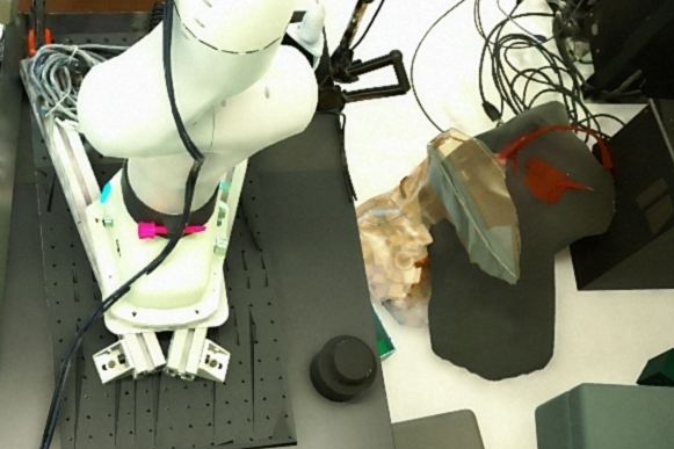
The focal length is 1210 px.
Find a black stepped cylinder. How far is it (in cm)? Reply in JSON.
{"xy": [338, 375], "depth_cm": 155.7}
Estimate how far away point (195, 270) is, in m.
1.489
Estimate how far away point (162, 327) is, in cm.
154.1
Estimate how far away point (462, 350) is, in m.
2.466
